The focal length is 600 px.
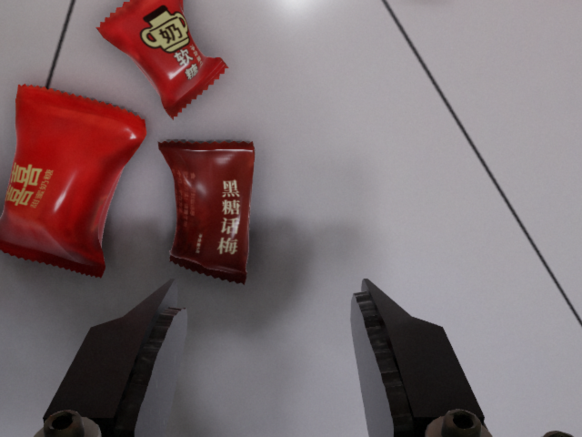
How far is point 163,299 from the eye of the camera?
133 millimetres

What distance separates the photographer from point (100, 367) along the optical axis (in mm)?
105

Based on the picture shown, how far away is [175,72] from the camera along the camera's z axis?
0.189 meters

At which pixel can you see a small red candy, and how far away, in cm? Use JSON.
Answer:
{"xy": [166, 51], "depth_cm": 18.8}

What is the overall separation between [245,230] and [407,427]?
0.406 feet

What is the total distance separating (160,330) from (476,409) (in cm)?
6.2

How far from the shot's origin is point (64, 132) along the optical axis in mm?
198

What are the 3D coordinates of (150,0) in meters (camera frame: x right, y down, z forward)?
(-0.046, -0.071, 0.194)

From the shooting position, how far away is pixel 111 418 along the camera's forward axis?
0.304ft

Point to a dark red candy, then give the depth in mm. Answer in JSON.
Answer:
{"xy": [210, 184], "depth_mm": 208}

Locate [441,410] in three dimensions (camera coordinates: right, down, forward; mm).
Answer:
(24, 30, 95)

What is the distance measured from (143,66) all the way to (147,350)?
0.108 m

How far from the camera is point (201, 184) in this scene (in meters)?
0.208

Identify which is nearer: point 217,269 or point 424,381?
point 424,381

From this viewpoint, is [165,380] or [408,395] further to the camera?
[165,380]

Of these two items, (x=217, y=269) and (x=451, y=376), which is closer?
(x=451, y=376)

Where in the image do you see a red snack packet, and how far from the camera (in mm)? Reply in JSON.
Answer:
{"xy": [40, 226], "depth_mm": 198}

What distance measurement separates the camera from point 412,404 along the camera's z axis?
9.7cm

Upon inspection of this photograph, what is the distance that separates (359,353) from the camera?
0.134 metres

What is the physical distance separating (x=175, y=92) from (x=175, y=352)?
95mm
